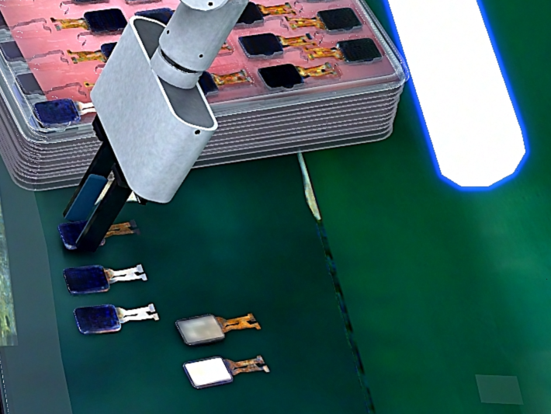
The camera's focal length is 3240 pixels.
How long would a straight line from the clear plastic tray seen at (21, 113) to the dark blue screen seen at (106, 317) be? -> Approximately 23 cm.
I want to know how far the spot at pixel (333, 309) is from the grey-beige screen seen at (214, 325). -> Just about 12 cm.
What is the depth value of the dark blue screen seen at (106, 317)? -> I'd estimate 291 cm.
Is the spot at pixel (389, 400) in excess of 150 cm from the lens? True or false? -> true
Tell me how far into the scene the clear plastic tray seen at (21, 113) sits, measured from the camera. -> It's about 302 cm away.
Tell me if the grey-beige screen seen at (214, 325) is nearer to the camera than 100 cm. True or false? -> false
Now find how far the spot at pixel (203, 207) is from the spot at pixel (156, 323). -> Around 17 cm, point to point.
